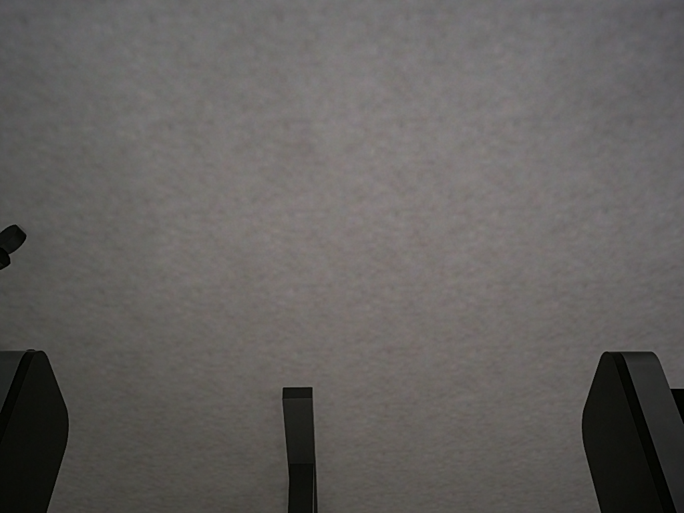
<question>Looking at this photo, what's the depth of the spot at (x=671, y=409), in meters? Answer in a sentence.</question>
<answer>The camera sees the spot at (x=671, y=409) at a depth of 0.11 meters.</answer>
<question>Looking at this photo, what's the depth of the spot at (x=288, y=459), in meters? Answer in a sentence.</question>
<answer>The camera sees the spot at (x=288, y=459) at a depth of 2.03 meters.</answer>
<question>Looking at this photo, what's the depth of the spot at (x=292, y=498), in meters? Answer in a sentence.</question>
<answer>The camera sees the spot at (x=292, y=498) at a depth of 1.97 meters.</answer>
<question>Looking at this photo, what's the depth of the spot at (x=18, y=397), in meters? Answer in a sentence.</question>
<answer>The camera sees the spot at (x=18, y=397) at a depth of 0.11 meters.</answer>
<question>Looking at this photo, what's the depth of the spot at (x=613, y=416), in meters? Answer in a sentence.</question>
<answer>The camera sees the spot at (x=613, y=416) at a depth of 0.12 meters.</answer>
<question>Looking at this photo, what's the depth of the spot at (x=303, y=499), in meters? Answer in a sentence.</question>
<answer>The camera sees the spot at (x=303, y=499) at a depth of 1.97 meters.</answer>
